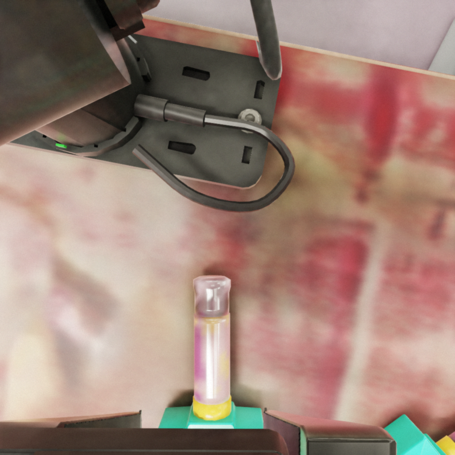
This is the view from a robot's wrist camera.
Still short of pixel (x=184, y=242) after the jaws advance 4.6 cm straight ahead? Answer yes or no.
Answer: Yes.
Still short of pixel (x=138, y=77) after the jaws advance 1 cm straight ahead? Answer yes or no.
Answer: Yes.
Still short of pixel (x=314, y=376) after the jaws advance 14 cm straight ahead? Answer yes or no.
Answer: No.
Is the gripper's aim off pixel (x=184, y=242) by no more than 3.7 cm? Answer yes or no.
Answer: No.
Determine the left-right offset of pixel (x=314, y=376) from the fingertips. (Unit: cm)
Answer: 6.2 cm to the right, more or less.
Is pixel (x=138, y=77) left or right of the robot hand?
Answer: Confirmed: left.
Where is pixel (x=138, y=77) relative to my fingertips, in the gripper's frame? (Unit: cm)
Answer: It's 3.4 cm to the left, 15.5 cm up and 2.6 cm forward in the gripper's frame.
